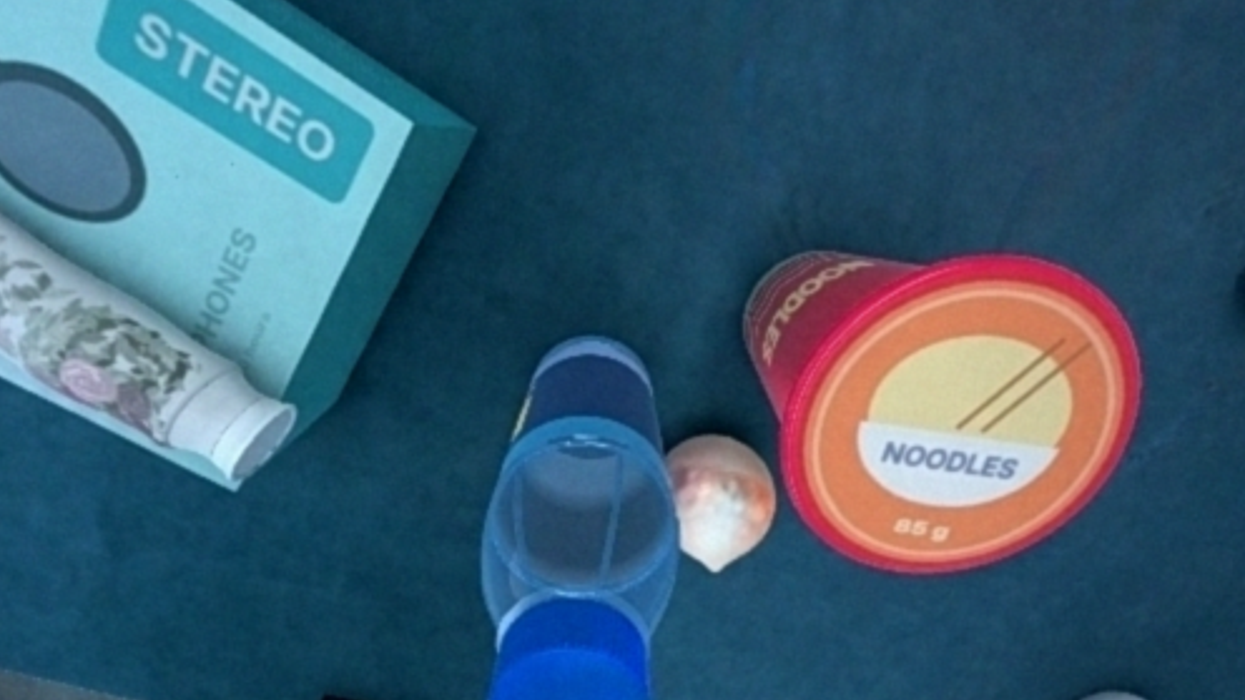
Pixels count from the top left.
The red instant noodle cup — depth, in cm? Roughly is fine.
~18 cm
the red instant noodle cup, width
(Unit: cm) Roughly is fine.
~11 cm
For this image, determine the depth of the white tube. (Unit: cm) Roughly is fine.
~18 cm
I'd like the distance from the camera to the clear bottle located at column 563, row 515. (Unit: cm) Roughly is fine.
~15 cm
